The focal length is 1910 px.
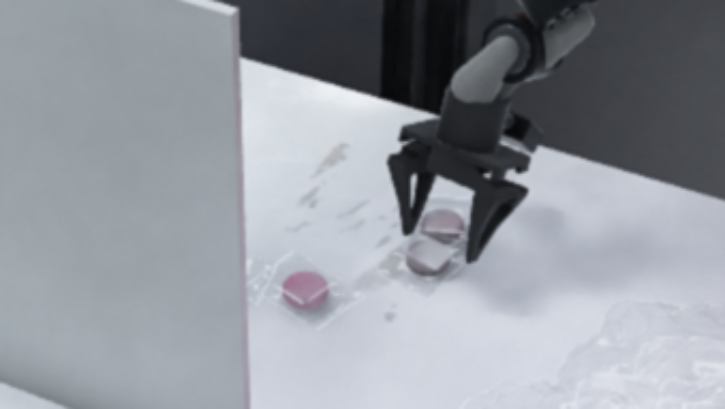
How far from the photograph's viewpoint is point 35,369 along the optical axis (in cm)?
159.2

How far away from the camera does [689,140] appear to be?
10.340ft

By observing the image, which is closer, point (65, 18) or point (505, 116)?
point (65, 18)

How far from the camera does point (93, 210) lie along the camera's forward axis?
144.1cm

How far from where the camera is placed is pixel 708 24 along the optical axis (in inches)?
134.65

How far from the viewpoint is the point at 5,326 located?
1576 millimetres

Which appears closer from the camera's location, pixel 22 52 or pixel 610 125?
pixel 22 52

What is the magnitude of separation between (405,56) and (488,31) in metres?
0.509

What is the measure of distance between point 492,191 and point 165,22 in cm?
42.8

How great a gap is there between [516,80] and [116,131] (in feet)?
1.267

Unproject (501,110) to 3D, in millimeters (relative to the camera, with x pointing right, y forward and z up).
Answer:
(119, 1641, 81)

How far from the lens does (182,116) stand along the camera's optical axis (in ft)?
4.394

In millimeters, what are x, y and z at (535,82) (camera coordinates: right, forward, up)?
(296, 3272, 209)

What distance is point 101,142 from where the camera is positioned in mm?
1392

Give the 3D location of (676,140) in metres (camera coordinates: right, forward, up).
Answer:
(0.517, 3.151, 0.106)

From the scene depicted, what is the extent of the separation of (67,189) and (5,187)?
0.061 metres

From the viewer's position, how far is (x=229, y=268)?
1411 millimetres

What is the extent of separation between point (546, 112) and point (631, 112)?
14.4 centimetres

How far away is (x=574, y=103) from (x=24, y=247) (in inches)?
72.54

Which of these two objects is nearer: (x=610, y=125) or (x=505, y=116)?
(x=505, y=116)

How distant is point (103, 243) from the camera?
145.8 cm

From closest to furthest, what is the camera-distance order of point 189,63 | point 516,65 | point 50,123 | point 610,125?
point 189,63 < point 50,123 < point 516,65 < point 610,125

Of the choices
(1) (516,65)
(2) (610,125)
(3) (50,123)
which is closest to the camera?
(3) (50,123)
